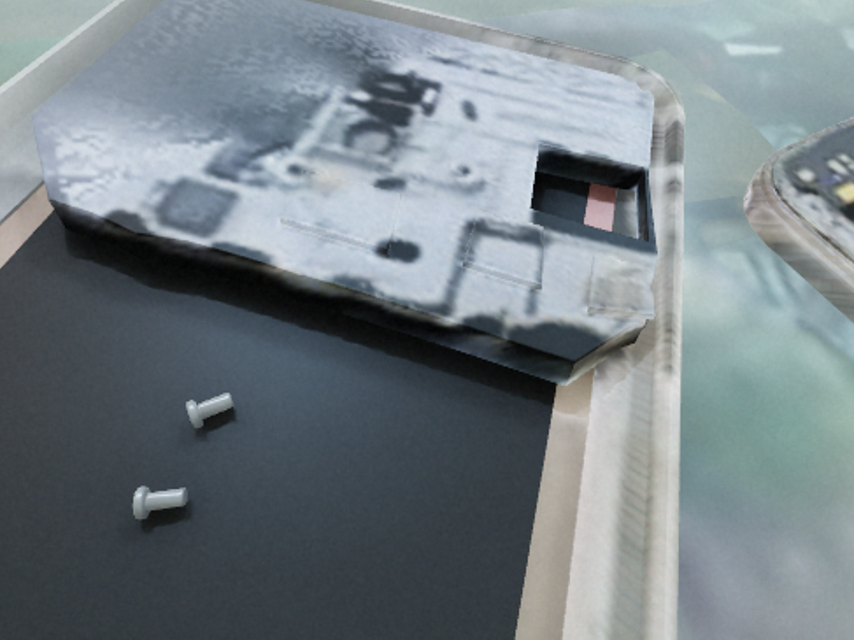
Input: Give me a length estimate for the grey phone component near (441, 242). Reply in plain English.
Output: Estimated 7.3 centimeters.
